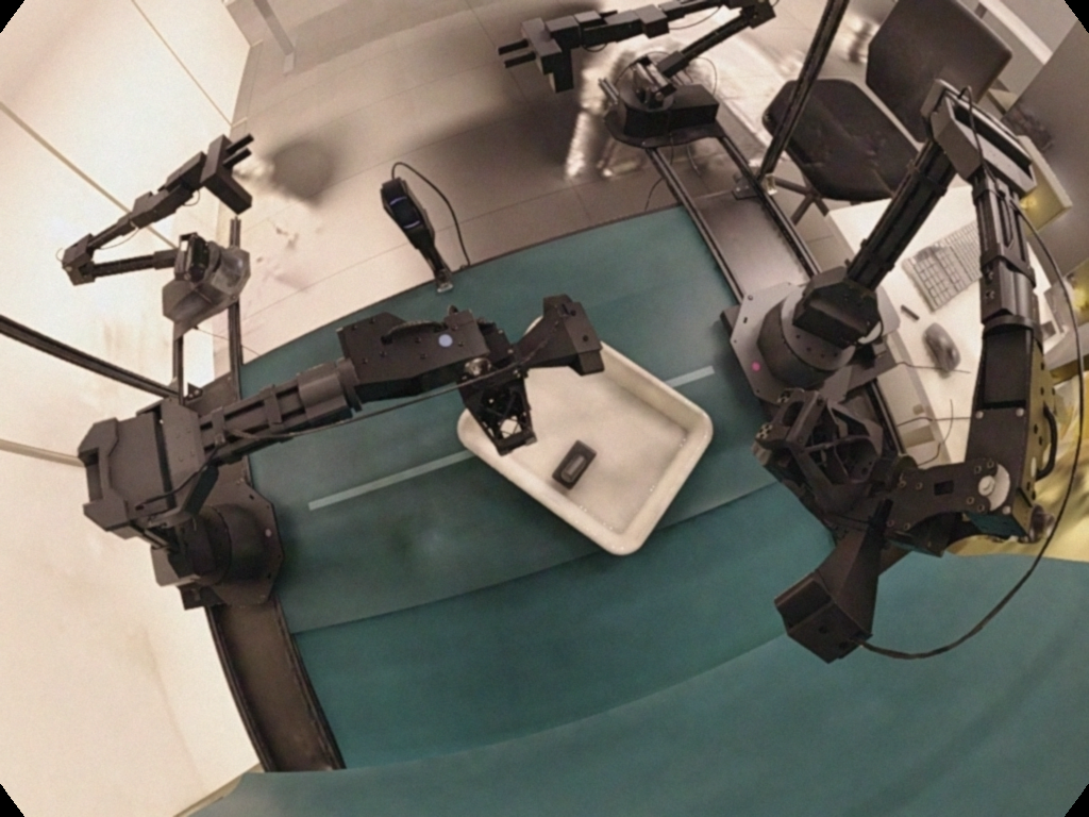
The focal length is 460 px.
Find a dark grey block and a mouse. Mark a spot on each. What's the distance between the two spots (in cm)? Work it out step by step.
Dark grey block: at (581, 454), depth ≈ 60.5 cm
Mouse: at (935, 335), depth ≈ 62.6 cm
Difference across the image ≈ 71.2 cm
Depth difference = 62.6 - 60.5 = 2.1 cm
Distance = √(difference across the image² + depth difference²) = √(71.2² + 2.1²) = 71.2 cm
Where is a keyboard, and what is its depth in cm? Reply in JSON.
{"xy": [933, 269], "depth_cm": 66.0}
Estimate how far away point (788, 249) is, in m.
0.685
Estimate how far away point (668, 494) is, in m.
0.567
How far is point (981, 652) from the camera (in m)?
0.256
